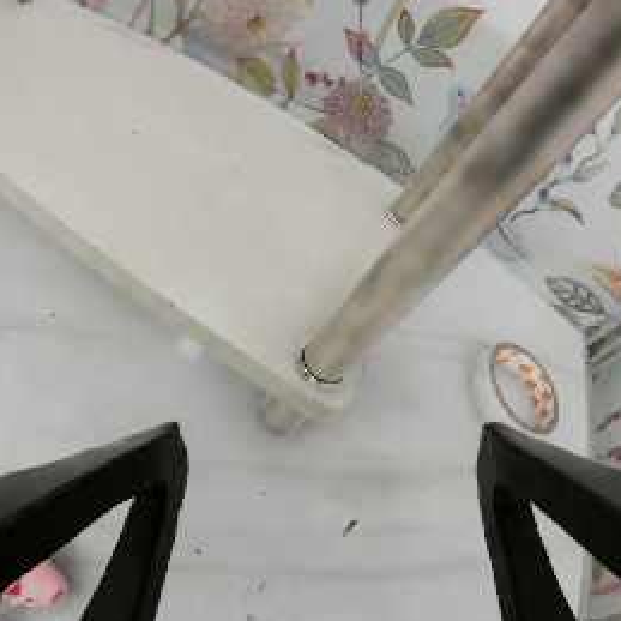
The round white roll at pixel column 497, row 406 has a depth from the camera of 12.1in.
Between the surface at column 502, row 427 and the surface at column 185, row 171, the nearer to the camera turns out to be the surface at column 502, row 427.
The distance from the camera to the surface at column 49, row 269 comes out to 9.5in.
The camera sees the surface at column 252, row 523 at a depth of 8.2in.
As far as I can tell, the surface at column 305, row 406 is 7.9in from the camera.
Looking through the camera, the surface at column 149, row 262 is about 7.8in away.
